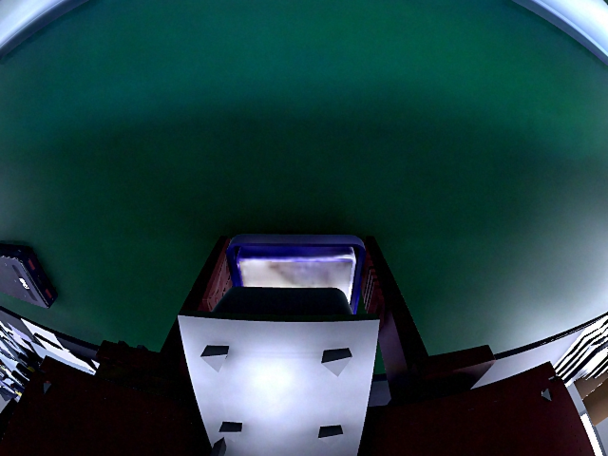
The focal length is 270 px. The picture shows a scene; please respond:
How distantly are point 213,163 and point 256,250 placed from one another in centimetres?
4.7

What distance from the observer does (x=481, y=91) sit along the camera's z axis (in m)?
0.100

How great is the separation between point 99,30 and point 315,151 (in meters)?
0.135

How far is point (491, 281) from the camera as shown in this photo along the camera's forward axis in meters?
0.167

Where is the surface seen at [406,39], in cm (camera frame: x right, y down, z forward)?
(4.5, -8.3, 9.1)

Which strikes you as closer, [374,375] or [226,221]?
[226,221]

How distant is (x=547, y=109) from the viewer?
0.324ft

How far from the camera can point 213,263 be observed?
11.1 cm

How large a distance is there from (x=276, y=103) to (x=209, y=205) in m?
0.064

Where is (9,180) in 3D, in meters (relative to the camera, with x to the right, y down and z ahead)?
(-0.242, -0.040, 0.119)

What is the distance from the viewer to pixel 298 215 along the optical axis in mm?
138

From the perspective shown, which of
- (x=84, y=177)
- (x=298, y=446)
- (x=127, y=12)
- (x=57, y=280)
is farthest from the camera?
(x=57, y=280)

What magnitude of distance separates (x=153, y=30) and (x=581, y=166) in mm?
278

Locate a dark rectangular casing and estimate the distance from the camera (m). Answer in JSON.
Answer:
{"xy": [54, 294], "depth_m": 0.178}

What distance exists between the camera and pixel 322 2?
0.084 m

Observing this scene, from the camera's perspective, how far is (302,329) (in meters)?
0.032

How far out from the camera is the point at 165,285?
0.549ft

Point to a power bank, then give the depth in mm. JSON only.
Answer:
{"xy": [17, 275], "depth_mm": 147}

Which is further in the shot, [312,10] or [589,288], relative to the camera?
[589,288]
